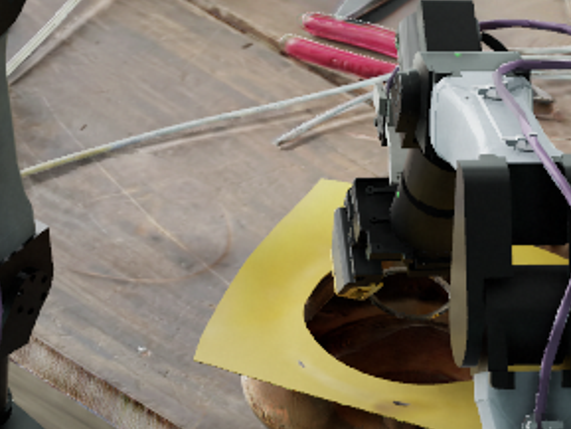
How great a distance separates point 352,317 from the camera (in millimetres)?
3848

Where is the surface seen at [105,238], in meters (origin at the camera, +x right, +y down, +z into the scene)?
(-0.132, 0.017, 3.992)

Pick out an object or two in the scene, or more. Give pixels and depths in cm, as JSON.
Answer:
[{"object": "yellow sheet", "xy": [271, 346], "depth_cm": 369.5}]

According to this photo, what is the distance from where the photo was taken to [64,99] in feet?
13.612

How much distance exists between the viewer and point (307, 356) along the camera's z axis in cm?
368.8

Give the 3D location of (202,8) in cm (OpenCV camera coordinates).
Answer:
(-6.5, -16.2, 427.8)

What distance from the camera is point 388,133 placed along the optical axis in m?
3.699

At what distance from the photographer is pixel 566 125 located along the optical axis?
416.9 centimetres

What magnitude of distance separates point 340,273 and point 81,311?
288 millimetres

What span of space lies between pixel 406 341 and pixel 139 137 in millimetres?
370

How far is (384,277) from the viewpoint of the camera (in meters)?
3.863

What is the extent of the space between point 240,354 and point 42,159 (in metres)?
0.441

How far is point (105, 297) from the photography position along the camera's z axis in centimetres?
392.6

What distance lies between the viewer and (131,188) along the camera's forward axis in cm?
405.0
